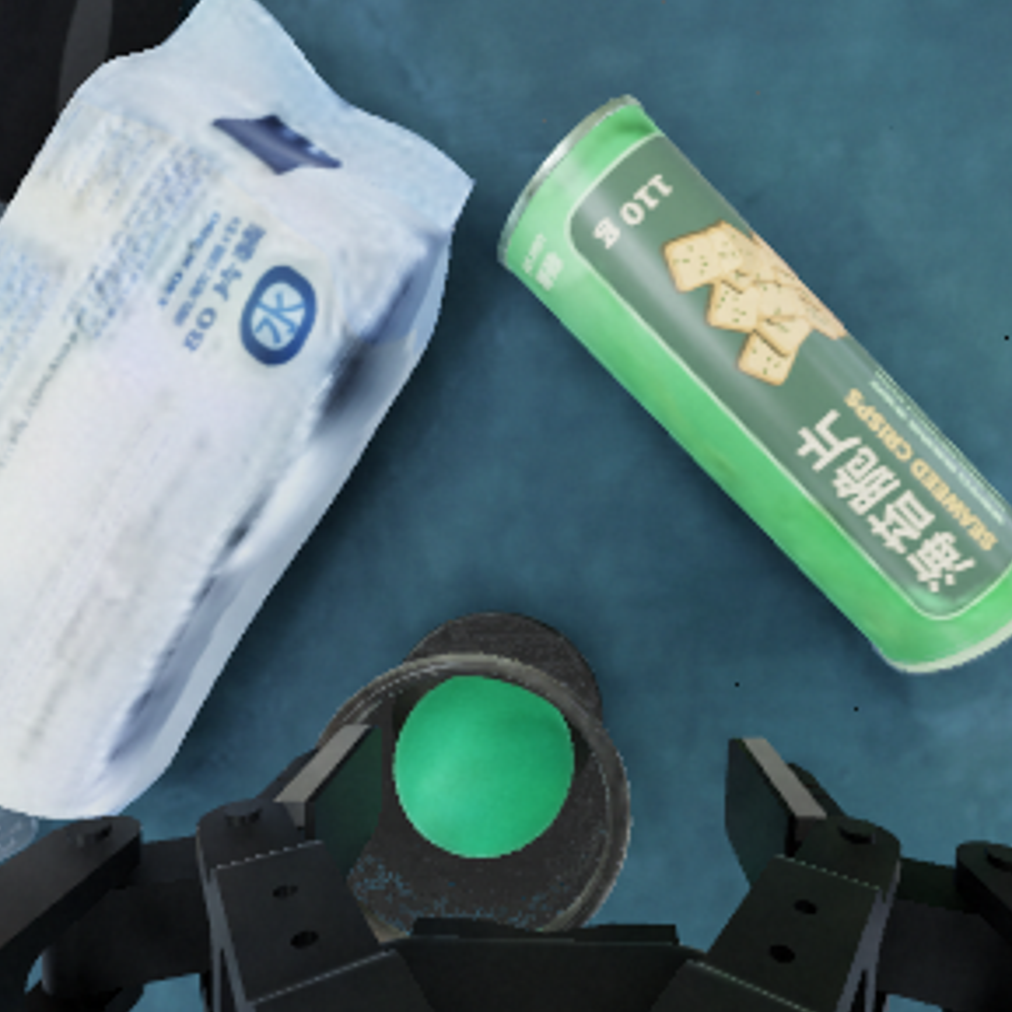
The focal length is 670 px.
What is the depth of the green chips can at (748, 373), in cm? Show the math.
Actual size ≈ 19.0 cm
Opposite edges: (548, 158), (983, 627)
Size in the image = √((983 − 548)² + (627 − 158)²) = 640 px
Distance from the camera = focal length × actual size / size in the image = 670 × 19.0 / 640 = 19.9 cm
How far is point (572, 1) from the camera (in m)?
0.247
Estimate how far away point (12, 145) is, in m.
0.197
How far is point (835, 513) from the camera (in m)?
0.204
